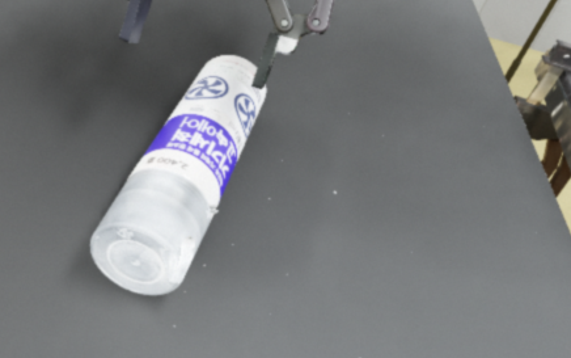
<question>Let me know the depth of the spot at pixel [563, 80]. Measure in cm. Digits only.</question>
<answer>70.5</answer>
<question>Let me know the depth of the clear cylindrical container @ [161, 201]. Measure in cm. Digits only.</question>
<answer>31.8</answer>
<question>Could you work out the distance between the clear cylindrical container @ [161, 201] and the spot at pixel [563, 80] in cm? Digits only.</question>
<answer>58.0</answer>
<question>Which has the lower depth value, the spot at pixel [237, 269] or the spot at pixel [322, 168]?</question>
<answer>spot at pixel [237, 269]</answer>
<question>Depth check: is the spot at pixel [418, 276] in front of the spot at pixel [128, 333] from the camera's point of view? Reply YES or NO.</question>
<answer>NO.</answer>
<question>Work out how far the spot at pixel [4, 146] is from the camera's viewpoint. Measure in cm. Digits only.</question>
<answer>39.5</answer>
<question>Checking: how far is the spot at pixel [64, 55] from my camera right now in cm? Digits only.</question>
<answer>49.6</answer>
